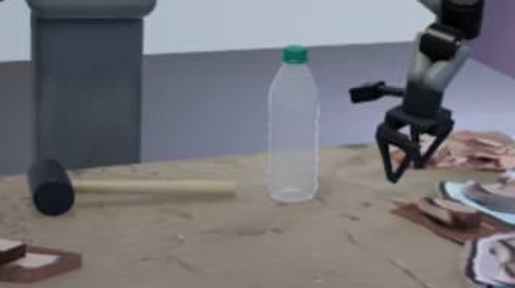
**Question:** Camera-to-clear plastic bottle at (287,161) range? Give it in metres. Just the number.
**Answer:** 2.0

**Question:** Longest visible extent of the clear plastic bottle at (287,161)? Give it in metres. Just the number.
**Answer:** 0.2

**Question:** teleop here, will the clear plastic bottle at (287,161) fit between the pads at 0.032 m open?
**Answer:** no

